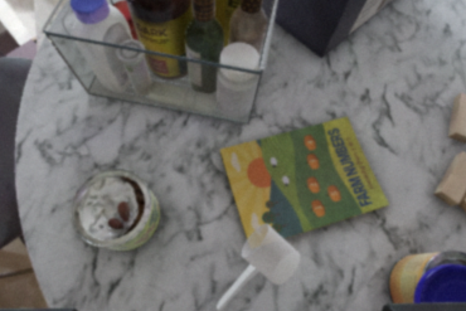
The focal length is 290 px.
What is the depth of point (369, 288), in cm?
34.1
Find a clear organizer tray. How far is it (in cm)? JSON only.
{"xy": [185, 92], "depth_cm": 37.5}
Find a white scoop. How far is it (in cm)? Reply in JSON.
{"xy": [286, 261], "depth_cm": 30.7}
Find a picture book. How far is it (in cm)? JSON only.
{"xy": [289, 198], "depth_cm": 37.3}
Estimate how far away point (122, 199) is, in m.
0.34
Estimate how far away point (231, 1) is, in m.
0.38
